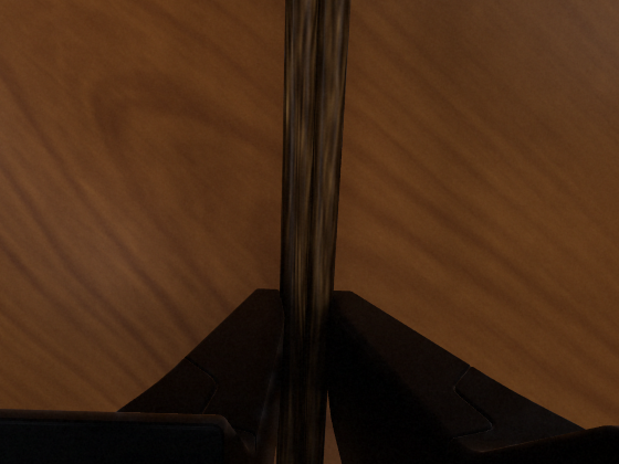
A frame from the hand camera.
The camera is separated from pixel (42, 85) by 146 mm.
The camera is separated from the brown wooden chopstick located at (292, 236) by 102 mm.
The camera is separated from pixel (478, 271) by 164 mm.
The camera is separated from pixel (589, 192) by 164 mm.
The camera is separated from pixel (407, 380) by 74 mm.
